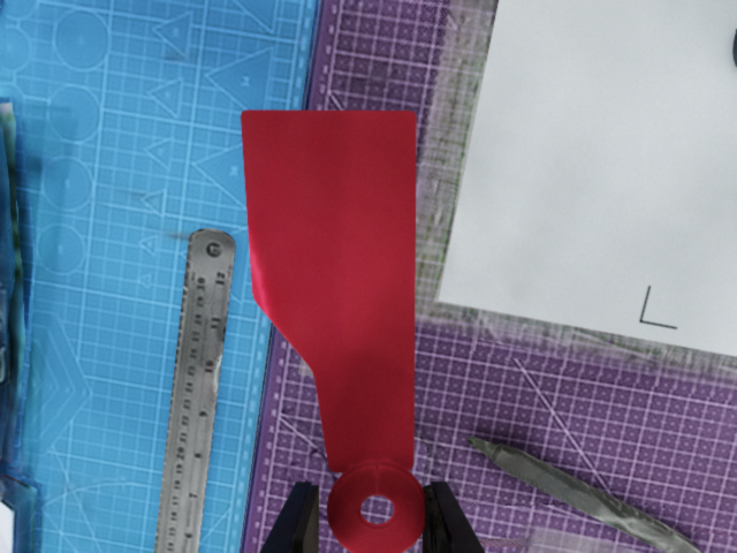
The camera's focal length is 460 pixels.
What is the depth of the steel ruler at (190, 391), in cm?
27.0
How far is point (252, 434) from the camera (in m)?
0.27
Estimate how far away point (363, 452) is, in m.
0.18
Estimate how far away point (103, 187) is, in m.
0.26
